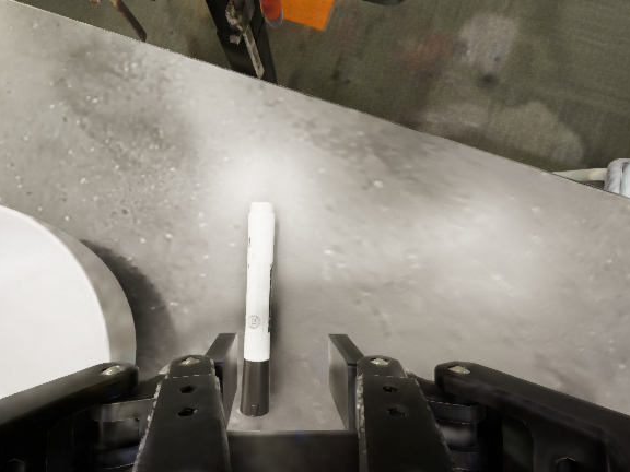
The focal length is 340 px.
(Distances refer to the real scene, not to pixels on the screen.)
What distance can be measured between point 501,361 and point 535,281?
0.052 metres

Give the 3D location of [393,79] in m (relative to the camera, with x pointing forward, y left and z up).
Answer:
(1.234, -0.265, 0.547)

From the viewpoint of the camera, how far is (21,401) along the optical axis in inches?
2.44

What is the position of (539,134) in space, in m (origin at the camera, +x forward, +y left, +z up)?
(1.221, -0.731, 0.334)

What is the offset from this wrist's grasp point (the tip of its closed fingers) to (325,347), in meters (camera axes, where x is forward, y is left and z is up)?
(0.083, -0.019, -0.022)

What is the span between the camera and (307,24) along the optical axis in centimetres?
124.6

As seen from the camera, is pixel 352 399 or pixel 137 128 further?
pixel 137 128

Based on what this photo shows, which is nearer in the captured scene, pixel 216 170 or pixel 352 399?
pixel 352 399

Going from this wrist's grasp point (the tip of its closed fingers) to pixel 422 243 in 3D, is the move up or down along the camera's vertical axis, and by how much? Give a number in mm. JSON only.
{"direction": "up", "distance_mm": 44}

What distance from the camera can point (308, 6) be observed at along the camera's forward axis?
1.250 meters

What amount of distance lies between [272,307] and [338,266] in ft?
0.165

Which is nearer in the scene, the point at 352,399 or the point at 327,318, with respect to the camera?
the point at 352,399

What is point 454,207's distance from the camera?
22.5cm

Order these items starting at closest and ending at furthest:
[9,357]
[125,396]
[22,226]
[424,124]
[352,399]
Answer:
[125,396] < [352,399] < [22,226] < [9,357] < [424,124]

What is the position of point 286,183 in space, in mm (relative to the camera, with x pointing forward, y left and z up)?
(226, 20, 35)

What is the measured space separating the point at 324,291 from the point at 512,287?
113 mm

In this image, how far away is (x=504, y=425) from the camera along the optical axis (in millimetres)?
83

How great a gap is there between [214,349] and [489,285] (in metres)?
0.177

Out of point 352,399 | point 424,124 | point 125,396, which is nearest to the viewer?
point 125,396

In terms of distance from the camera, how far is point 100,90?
23.0 cm

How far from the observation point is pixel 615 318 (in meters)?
0.221

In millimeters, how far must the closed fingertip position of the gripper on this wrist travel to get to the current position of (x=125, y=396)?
67

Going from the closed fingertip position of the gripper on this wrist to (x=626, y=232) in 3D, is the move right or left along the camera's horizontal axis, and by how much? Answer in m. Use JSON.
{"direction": "right", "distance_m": 0.194}

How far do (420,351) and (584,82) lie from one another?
141.8cm

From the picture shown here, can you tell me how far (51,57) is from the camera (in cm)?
23.2

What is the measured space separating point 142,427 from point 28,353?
20.4 centimetres

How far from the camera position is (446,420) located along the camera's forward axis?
85 millimetres
